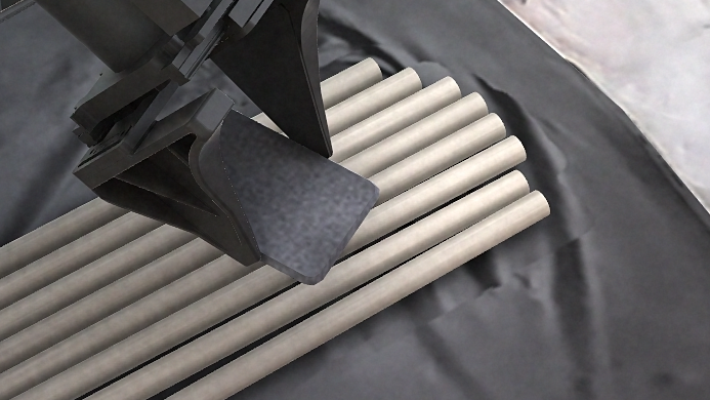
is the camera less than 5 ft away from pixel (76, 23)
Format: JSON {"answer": true}
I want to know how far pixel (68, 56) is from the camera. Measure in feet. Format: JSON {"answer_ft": 4.6}
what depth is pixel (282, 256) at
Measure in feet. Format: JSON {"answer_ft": 4.1}
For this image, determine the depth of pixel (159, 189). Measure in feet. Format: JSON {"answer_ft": 4.0}
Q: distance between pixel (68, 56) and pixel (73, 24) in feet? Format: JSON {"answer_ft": 0.6}
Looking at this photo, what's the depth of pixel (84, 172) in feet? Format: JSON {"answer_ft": 4.0}
